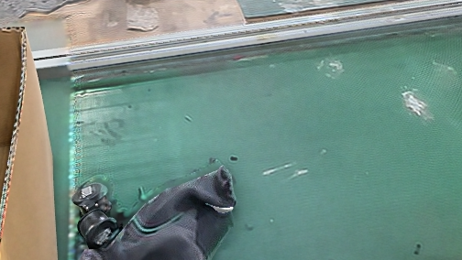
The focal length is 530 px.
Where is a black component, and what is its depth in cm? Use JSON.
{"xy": [83, 199], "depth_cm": 53.2}
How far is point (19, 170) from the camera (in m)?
0.390
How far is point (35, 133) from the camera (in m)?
0.459
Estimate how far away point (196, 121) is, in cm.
64.0
